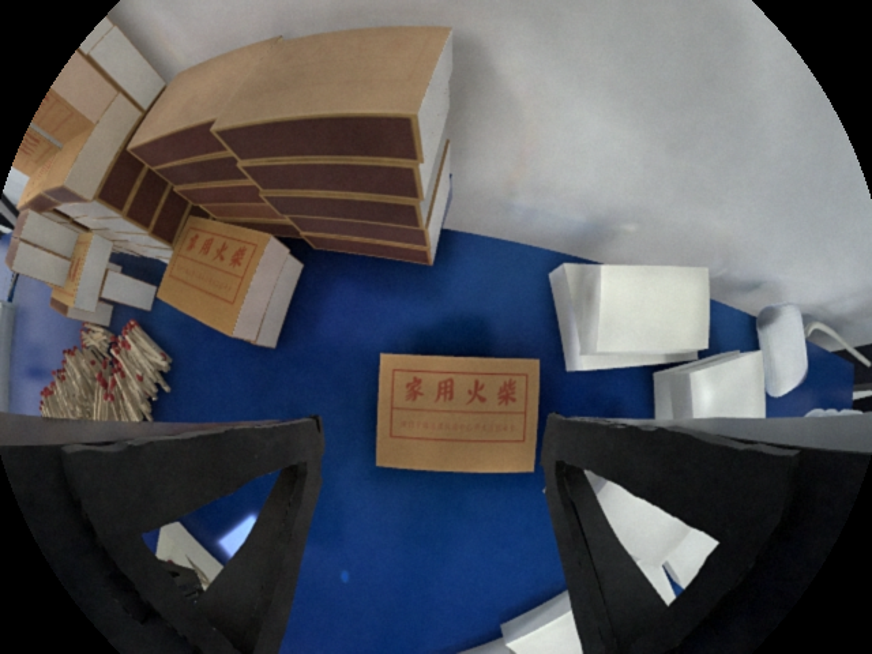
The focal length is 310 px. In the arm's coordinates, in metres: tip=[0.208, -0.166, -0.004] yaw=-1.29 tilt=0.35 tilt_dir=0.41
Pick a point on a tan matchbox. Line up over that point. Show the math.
Tan matchbox: at (458, 432)
Going straight down, the gripper lands at: (434, 431)
Error right in the picture ~ 0.007 m
Error up in the picture ~ 0.000 m
Picture right, in the arm's axes = (cos(yaw), sin(yaw)) = (cos(-1.29), sin(-1.29)) = (0.277, -0.961)
Picture up, in the arm's axes = (-sin(yaw), cos(yaw)) = (0.961, 0.277)
Move = error right * picture right + error up * picture up = 0.007 * (0.277, -0.961) + 0.000 * (0.961, 0.277) = (0.002, -0.007) m
New position = tip + move = (0.208, -0.166) + (0.002, -0.007) = (0.210, -0.173) m
Length of the move = sqrt(0.002**2 + (-0.007)**2) = 0.007 m
Already lined up (within 0.02 m)? 0.007 < 0.02, so yes
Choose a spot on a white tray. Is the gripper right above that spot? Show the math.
White tray: at (665, 292)
Going straight down, the gripper lands at: (434, 431)
Error right in the picture ~ 0.076 m
Error up in the picture ~ 0.042 m
Picture right, in the arm's axes = (cos(yaw), sin(yaw)) = (cos(-1.29), sin(-1.29)) = (0.277, -0.961)
Picture up, in the arm's axes = (-sin(yaw), cos(yaw)) = (0.961, 0.277)
Move = error right * picture right + error up * picture up = 0.076 * (0.277, -0.961) + 0.042 * (0.961, 0.277) = (0.061, -0.061) m
New position = tip + move = (0.208, -0.166) + (0.061, -0.061) = (0.269, -0.227) m
Length of the move = sqrt(0.061**2 + (-0.061)**2) = 0.086 m
Lined up (within 0.02 m)? 0.086 >= 0.02, so no
